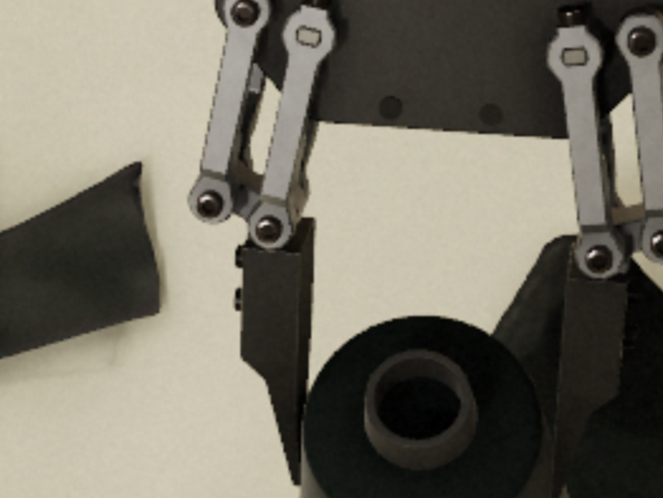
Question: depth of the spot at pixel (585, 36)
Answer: Approximately 0.468 metres

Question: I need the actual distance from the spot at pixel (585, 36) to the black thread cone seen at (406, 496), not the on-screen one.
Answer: Approximately 0.103 metres

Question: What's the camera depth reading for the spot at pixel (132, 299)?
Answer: Approximately 0.776 metres

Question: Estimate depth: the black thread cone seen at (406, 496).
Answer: Approximately 0.501 metres

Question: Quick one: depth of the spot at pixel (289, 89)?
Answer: Approximately 0.481 metres

